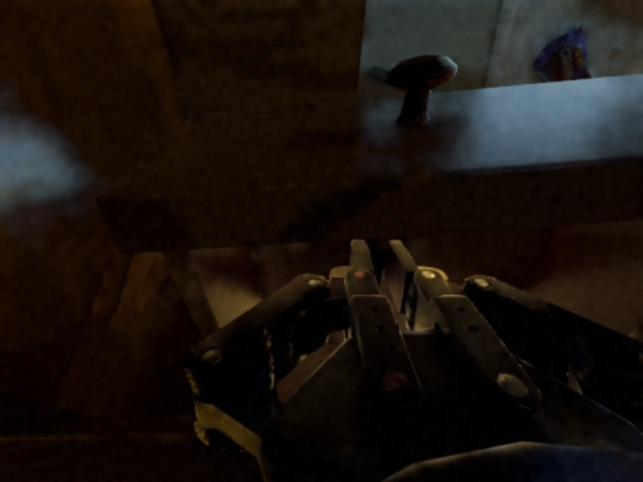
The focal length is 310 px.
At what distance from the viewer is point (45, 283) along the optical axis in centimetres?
19.0

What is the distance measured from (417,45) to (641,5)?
22.2cm

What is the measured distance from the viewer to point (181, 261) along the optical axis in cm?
11.1

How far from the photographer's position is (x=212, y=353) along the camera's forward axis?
0.082 metres

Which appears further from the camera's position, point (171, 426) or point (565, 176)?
point (171, 426)

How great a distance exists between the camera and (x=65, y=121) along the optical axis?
0.210 m

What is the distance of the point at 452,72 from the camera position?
0.092 m

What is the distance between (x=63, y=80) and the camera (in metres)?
0.210

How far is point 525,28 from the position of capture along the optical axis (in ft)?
1.073

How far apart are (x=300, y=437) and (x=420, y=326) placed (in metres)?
0.066

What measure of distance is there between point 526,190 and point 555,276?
129mm

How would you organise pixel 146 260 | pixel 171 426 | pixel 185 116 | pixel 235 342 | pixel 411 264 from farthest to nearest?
pixel 185 116
pixel 146 260
pixel 171 426
pixel 411 264
pixel 235 342

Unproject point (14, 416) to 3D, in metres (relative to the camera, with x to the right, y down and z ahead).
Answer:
(-0.165, 0.094, 0.167)

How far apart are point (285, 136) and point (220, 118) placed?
1.75 inches

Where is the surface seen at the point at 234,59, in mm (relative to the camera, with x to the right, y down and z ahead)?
(-98, -204, 350)

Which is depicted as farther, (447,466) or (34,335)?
(34,335)

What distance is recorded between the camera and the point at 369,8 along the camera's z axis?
1.047 ft
